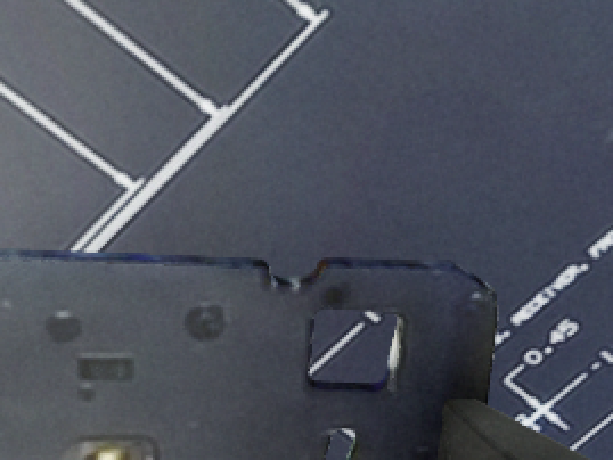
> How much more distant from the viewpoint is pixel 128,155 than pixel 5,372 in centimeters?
roughly 3.2 cm
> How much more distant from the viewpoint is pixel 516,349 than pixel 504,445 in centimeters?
roughly 5.8 cm
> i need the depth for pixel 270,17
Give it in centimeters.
roughly 15.1 cm
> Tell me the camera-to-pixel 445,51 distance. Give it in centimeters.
roughly 15.5 cm
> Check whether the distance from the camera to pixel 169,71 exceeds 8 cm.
yes
